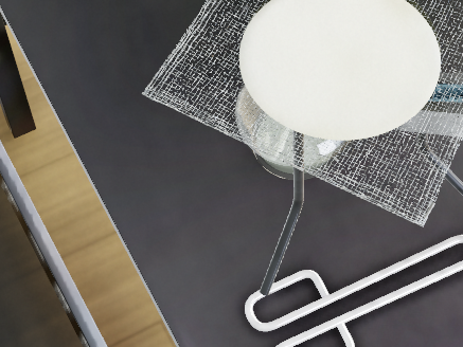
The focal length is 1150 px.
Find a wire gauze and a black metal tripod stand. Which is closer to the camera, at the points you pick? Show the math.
Wire gauze: at (379, 42), depth ≈ 59.2 cm
Black metal tripod stand: at (286, 237), depth ≈ 65.4 cm
Depths: 59.2 < 65.4
Answer: wire gauze
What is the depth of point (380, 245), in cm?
83.9
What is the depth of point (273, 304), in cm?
81.4
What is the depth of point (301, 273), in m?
0.82
